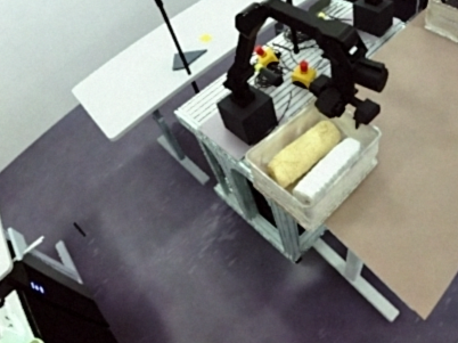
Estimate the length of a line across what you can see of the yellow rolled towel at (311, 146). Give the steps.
True span ≈ 21.5 cm
Edge pixels: (273, 177), (336, 127)
Span in pixels = √((336 - 273)² + (177 - 127)²) = 80 px
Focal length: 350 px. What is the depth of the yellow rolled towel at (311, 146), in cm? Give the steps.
Distance from the camera = focal length × true span / span in pixels = 350 × 21.5 / 80 = 94.1 cm
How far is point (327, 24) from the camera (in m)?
0.675
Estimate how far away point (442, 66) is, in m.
1.060
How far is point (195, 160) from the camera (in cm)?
225.8
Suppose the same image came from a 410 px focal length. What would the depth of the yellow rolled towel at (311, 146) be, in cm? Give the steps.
Distance from the camera = focal length × true span / span in pixels = 410 × 21.5 / 80 = 110.2 cm
